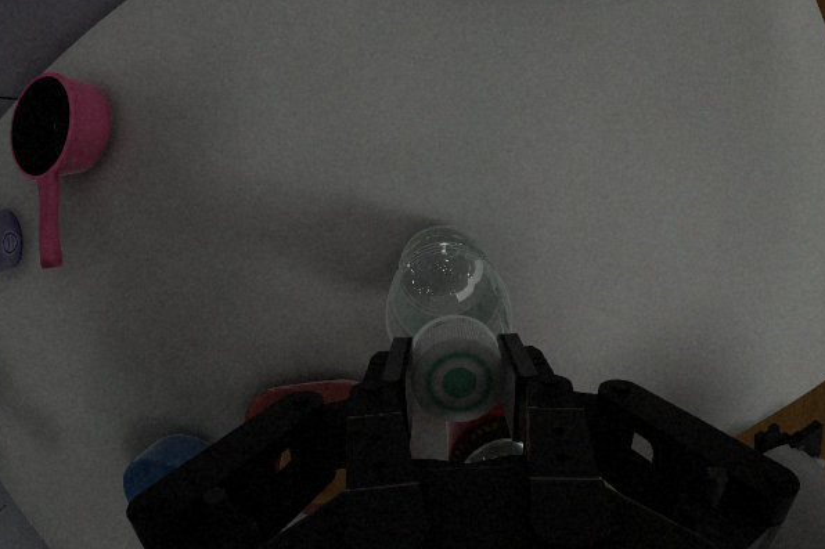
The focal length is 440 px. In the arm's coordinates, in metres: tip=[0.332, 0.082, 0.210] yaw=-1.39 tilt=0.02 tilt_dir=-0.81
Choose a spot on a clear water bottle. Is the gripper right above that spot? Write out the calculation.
Clear water bottle: at (433, 282)
Spot straight below the gripper: (442, 273)
Offset right in the picture ≈ -0.007 m
Offset up in the picture ≈ 0.025 m (as if seen from straight overhead; perspective puts the point's pixel below the landing spot)
Picture right, in the arm's axes = (cos(yaw), sin(yaw)) = (cos(-1.39), sin(-1.39)) = (0.180, -0.984)
Picture up, in the arm's axes = (-sin(yaw), cos(yaw)) = (0.984, 0.180)
Move = offset right × picture right + offset up × picture up = -0.007 × (0.180, -0.984) + 0.025 × (0.984, 0.180) = (0.023, 0.011) m
Goal = tip + move = (0.332, 0.082) + (0.023, 0.011) = (0.355, 0.093) m
Distance to move = √(0.023² + 0.011²) = 0.025 m
Lined up (within 0.02 m)? 0.025 ≥ 0.02, so no
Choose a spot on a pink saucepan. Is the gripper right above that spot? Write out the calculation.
Pink saucepan: at (49, 115)
Spot straight below the gripper: (442, 273)
Offset right in the picture ≈ -0.341 m
Offset up in the picture ≈ 0.167 m
Picture right, in the arm's axes = (cos(yaw), sin(yaw)) = (cos(-1.39), sin(-1.39)) = (0.180, -0.984)
Picture up, in the arm's axes = (-sin(yaw), cos(yaw)) = (0.984, 0.180)
Move = offset right × picture right + offset up × picture up = -0.341 × (0.180, -0.984) + 0.167 × (0.984, 0.180) = (0.103, 0.366) m
Goal = tip + move = (0.332, 0.082) + (0.103, 0.366) = (0.435, 0.448) m
Distance to move = √(0.103² + 0.366²) = 0.380 m
Lined up (within 0.02 m)? 0.380 ≥ 0.02, so no
